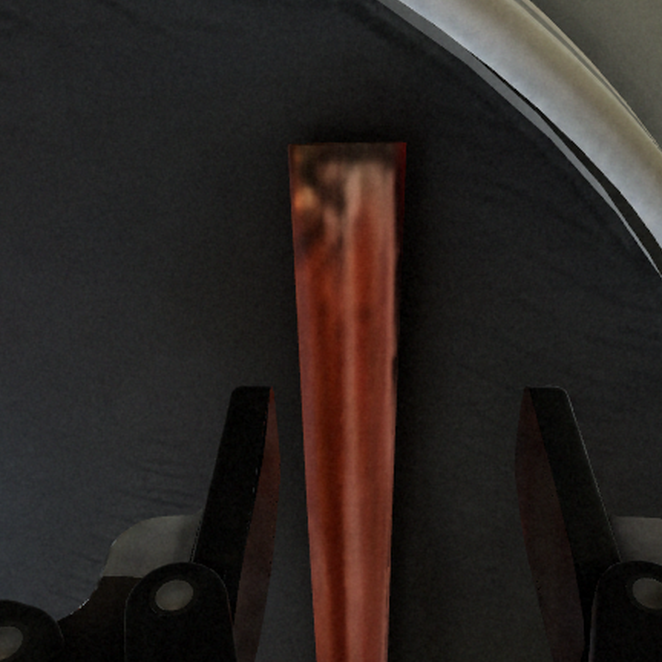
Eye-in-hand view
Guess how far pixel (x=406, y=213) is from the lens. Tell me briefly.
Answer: That's 152 millimeters.
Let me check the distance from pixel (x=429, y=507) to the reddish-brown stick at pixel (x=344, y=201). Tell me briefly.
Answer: I'd say 88 millimeters.
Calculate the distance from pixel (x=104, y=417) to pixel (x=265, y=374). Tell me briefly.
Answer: 40 millimeters
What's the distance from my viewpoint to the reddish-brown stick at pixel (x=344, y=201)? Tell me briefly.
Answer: The camera is 147 millimeters from the reddish-brown stick at pixel (x=344, y=201).
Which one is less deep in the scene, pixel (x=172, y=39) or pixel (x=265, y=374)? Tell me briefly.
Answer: The closer one is pixel (x=172, y=39).
